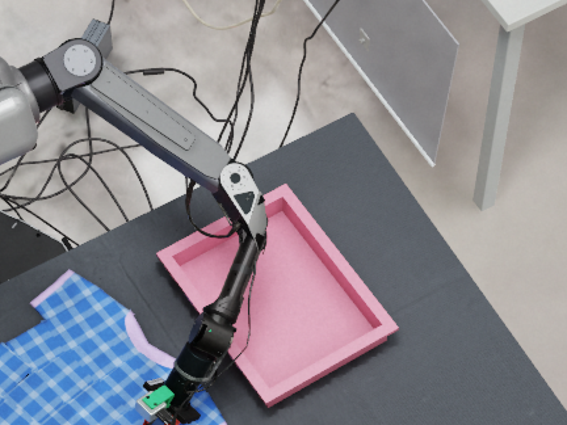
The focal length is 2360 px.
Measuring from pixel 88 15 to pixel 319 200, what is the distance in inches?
62.50

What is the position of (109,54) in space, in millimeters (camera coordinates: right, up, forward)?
(-438, 399, 5930)

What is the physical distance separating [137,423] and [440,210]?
1570 millimetres

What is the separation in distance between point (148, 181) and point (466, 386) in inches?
61.21

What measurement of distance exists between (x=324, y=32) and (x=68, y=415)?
75.54 inches

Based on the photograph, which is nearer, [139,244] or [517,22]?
[139,244]

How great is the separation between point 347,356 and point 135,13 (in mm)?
1895

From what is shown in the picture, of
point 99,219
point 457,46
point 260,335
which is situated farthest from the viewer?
point 99,219

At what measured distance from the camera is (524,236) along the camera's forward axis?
5656mm

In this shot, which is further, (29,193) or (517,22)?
(29,193)

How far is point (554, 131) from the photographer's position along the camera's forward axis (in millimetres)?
5823

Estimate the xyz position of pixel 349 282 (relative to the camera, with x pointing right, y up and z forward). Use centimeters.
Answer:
(12.4, -13.2, 442.7)

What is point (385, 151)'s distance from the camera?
18.974 feet

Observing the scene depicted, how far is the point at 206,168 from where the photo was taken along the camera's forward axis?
4203 mm

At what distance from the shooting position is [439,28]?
16.235 feet

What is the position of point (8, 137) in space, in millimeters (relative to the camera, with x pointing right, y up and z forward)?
(-459, 126, 3929)

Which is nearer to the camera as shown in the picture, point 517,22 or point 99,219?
point 517,22

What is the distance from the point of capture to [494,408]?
435.1cm

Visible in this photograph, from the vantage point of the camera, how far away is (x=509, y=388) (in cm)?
437.4

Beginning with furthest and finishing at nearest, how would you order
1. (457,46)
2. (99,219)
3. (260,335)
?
(99,219) → (457,46) → (260,335)

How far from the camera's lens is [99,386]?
171.49 inches

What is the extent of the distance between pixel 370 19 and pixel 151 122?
3.796 ft

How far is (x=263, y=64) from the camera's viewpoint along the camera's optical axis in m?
5.92
